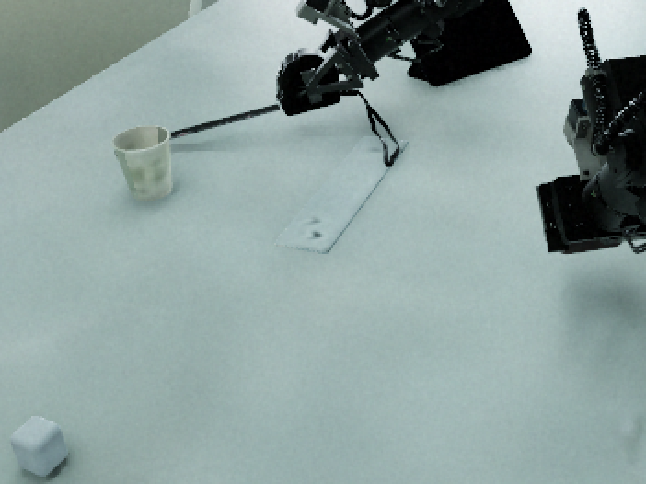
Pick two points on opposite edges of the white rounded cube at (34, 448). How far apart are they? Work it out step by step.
True size ≈ 4.6 cm
Endpoints: (18, 463), (60, 427)
Apparent size = √((60 - 18)² + (463 - 427)²) = 55 px
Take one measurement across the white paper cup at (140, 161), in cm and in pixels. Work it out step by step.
True size ≈ 9.9 cm
Endpoints: (140, 127), (140, 200)
Apparent size = 200 - 127 = 73 px
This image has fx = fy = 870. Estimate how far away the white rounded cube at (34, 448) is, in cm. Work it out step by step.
Distance = focal length · true size / apparent size = 870 · 4.6 / 55 = 72.8 cm
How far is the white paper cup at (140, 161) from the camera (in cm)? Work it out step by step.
Distance = focal length · true size / apparent size = 870 · 9.9 / 73 = 118.0 cm
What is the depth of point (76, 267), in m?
1.015
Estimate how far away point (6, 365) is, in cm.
87.1
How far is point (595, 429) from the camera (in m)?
0.773
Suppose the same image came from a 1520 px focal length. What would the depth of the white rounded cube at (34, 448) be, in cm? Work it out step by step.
Distance = focal length · true size / apparent size = 1520 · 4.6 / 55 = 127.1 cm
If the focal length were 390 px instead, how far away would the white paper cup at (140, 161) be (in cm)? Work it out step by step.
Distance = focal length · true size / apparent size = 390 · 9.9 / 73 = 52.9 cm
